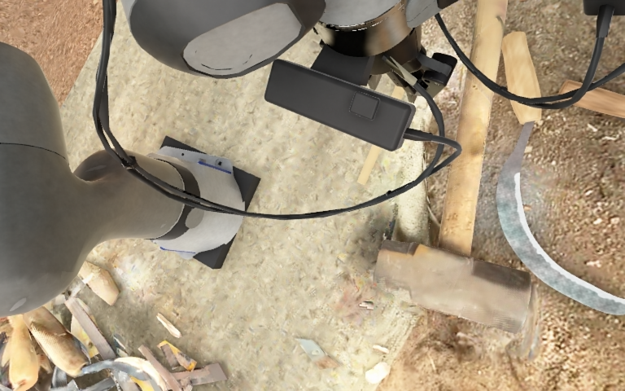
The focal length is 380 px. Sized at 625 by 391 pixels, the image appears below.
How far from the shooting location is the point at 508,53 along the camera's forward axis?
0.524m

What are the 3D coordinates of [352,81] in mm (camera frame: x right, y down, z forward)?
(31, -88, 293)

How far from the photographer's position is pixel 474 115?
0.492 meters

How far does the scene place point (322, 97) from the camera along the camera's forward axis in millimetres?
299

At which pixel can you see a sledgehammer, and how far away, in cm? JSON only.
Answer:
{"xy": [478, 285], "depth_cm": 45.3}

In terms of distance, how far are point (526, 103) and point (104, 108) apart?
1.197ft

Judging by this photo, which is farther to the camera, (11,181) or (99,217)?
(99,217)

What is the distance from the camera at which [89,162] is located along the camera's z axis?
43.7 centimetres

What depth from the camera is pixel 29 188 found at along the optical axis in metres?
0.306

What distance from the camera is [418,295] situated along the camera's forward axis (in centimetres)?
47.1

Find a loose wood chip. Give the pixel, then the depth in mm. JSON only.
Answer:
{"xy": [102, 285], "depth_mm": 703}

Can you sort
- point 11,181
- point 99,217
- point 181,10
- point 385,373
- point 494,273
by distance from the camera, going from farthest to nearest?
point 385,373 > point 494,273 > point 99,217 > point 11,181 > point 181,10

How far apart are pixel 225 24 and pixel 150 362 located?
2.067 ft

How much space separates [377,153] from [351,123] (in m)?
0.295

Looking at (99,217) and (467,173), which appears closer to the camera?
(99,217)

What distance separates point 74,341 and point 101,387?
0.098 metres

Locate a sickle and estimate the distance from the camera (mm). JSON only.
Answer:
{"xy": [517, 223], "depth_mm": 500}

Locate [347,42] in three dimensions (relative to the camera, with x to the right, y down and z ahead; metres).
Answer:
(0.025, -0.111, 0.274)

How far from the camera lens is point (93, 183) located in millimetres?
378

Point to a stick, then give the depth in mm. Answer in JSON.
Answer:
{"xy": [369, 160], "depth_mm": 578}

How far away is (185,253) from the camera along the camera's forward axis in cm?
64.6
